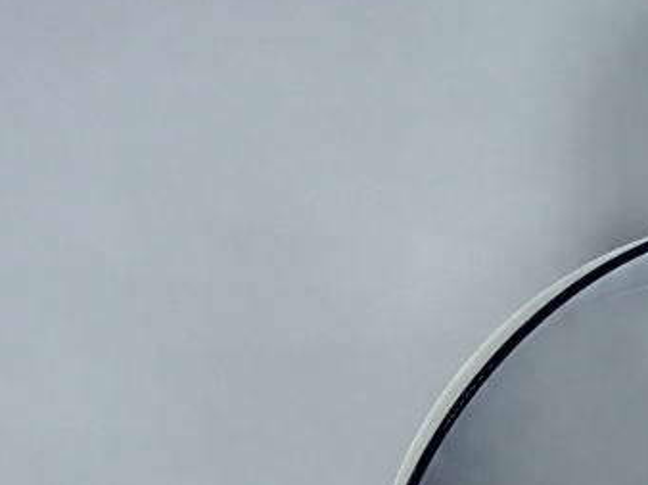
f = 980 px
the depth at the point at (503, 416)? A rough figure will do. 26 centimetres
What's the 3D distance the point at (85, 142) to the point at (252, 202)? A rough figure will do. 8 centimetres
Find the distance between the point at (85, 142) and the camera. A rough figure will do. 39 centimetres
